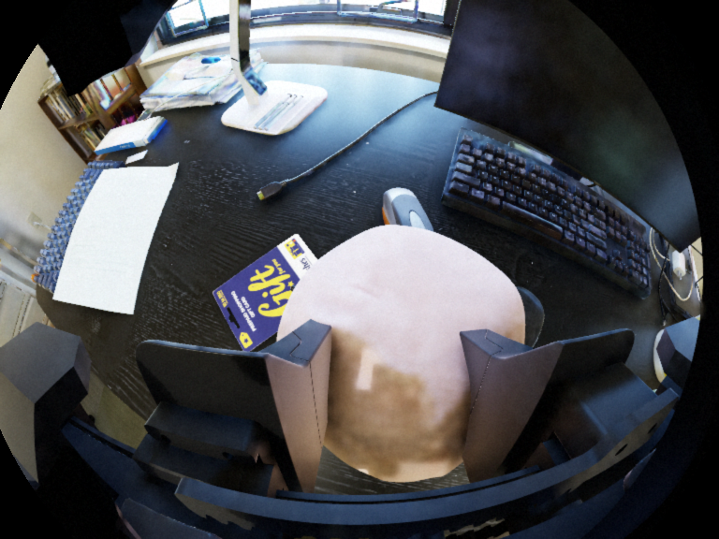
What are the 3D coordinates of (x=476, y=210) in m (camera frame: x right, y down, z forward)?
(0.159, -0.081, 0.341)

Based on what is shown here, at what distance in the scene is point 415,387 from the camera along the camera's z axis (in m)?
0.07

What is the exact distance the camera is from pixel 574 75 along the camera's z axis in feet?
0.60

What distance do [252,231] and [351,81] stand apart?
413 millimetres

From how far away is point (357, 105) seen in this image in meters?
0.46

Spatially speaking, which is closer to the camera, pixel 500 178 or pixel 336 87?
pixel 500 178

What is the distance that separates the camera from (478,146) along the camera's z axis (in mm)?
368

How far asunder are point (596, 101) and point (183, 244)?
0.58 m

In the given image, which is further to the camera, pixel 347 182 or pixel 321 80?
pixel 321 80

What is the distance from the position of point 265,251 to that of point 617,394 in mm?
346

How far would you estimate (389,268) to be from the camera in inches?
3.69

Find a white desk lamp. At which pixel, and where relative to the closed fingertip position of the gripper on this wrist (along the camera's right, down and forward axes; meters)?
(241, 17), offset (-0.202, -0.434, 0.165)

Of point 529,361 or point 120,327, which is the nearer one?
point 529,361

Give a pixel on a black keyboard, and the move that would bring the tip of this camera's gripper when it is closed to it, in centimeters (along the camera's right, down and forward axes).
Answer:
(475, 182), offset (15.1, -14.0, 22.4)

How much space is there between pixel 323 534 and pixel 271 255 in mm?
323

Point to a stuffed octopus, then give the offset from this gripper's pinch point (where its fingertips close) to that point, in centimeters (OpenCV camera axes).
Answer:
(393,436), offset (0.2, 3.0, -4.3)

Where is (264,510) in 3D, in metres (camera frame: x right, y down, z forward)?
(-0.012, 0.030, 0.023)

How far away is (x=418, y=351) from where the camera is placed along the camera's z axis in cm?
7.4

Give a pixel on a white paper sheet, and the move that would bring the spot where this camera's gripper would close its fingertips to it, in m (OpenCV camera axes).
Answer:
[101,263], offset (-0.431, -0.029, 0.190)

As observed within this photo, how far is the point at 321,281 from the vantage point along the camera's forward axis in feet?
0.32

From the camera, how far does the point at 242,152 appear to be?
0.41 m
